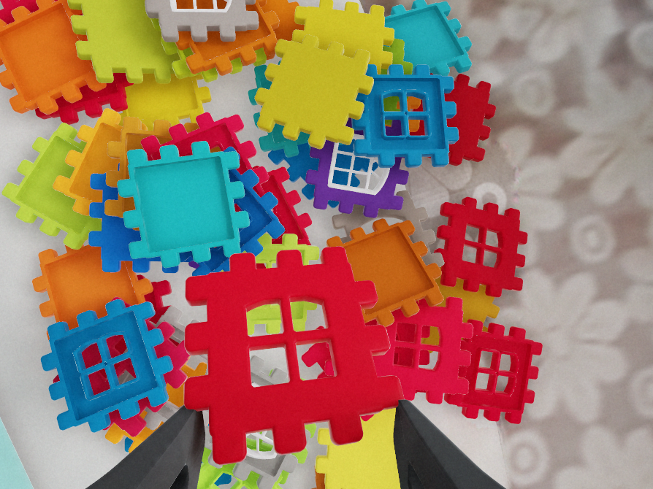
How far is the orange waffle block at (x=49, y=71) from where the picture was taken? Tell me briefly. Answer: Around 8.0 in.
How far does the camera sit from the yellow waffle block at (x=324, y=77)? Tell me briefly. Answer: Maybe 7.9 in.
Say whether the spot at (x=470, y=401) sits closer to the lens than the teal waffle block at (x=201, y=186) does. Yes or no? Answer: no
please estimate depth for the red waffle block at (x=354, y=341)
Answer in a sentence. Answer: It's 4.3 in away.
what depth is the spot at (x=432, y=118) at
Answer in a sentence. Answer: The depth is 8.3 in.
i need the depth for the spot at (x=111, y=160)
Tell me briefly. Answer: Somewhere near 7.9 in.
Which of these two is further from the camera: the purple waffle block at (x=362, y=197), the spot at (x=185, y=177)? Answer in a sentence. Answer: The purple waffle block at (x=362, y=197) is further away.
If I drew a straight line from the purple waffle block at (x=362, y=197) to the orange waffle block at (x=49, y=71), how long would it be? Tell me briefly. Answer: 7.1 in or so.
